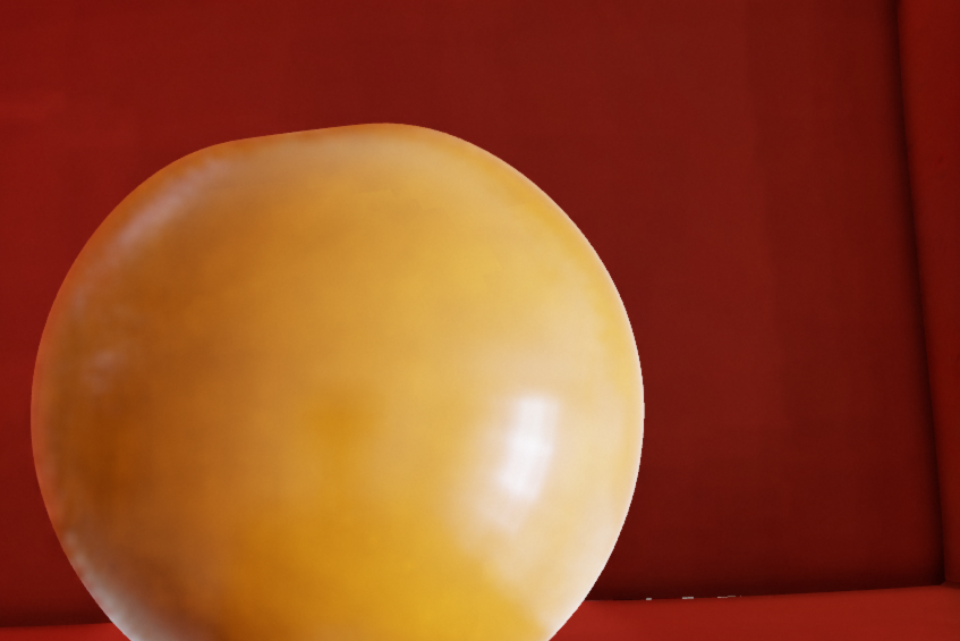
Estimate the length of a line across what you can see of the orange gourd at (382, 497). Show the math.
Real size ≈ 4.5 cm
Edge pixels: (43, 497), (632, 497)
Size in pixels = 632 - 43 = 589 px
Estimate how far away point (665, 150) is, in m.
0.283
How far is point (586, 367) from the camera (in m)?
0.083
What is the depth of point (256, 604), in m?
0.080
